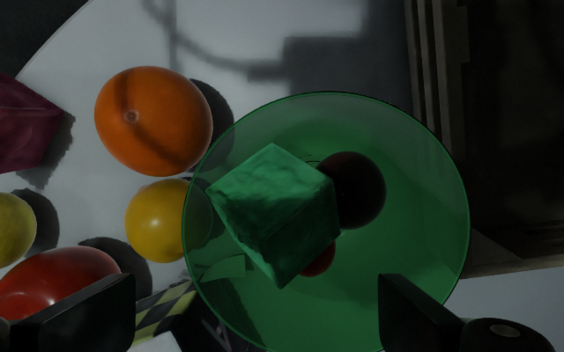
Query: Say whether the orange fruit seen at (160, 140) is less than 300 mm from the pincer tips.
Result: Yep
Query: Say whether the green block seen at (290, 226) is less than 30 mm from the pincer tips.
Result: Nope
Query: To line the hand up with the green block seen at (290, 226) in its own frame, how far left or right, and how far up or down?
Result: Right: 13 mm, up: 15 mm
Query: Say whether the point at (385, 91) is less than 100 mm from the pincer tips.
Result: Nope
